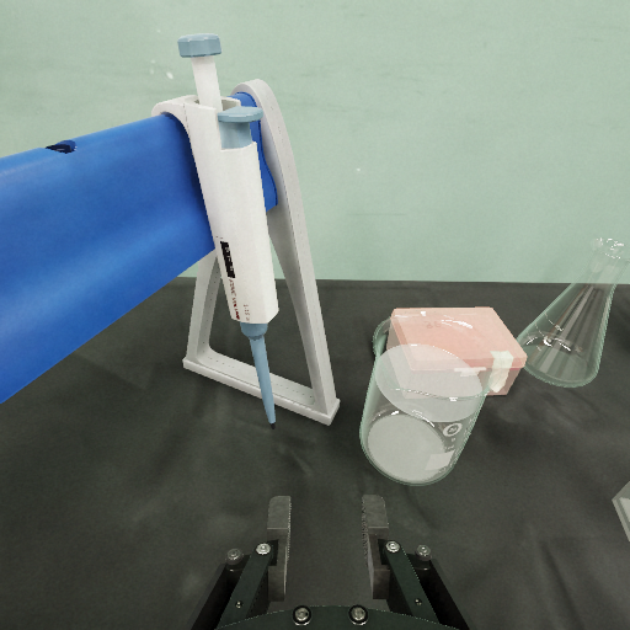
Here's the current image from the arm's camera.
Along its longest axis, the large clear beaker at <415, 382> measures 13.8 cm.
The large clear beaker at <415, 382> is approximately 8.2 cm in width.
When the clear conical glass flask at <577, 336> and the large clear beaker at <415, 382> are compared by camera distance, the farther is the clear conical glass flask.
